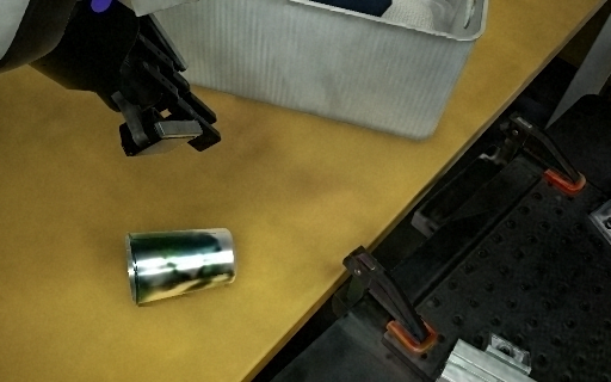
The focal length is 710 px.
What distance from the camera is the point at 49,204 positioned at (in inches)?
27.74

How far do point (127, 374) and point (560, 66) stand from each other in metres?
1.75

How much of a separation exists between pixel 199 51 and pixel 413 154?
0.26m

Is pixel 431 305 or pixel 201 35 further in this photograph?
pixel 201 35

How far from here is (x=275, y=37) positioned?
734mm

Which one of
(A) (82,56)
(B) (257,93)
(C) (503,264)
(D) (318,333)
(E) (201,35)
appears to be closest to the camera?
(A) (82,56)

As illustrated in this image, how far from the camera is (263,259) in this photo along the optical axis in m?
0.69

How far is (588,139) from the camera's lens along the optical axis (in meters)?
0.82

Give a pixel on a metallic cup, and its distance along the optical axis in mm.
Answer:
(185, 272), 621 mm

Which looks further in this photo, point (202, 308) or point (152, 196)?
point (152, 196)

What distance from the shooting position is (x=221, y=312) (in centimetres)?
65.4

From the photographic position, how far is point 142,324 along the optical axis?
0.64m

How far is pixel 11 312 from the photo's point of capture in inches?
24.88

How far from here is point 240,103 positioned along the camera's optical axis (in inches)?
32.15

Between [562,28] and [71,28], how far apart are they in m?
0.75

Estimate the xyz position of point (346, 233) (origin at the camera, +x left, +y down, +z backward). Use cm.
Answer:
(-4.2, 4.3, -72.3)

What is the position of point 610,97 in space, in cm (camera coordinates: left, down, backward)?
(-51.4, -15.8, -119.5)

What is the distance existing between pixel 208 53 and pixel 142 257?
0.27 meters
